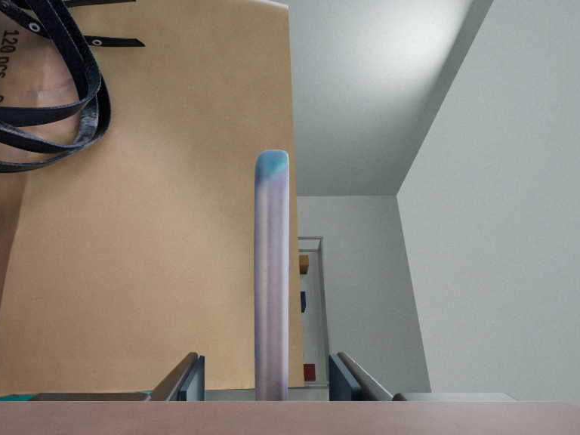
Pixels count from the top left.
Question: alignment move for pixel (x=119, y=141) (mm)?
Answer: 153 left; 168 up

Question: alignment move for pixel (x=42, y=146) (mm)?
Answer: 197 left; 144 up

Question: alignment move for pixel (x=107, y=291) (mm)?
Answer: 144 left; 14 up

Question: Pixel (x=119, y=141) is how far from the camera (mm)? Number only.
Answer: 467

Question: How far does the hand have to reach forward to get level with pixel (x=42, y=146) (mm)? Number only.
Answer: 210

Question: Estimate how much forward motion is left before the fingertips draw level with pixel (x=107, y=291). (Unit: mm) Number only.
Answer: 233

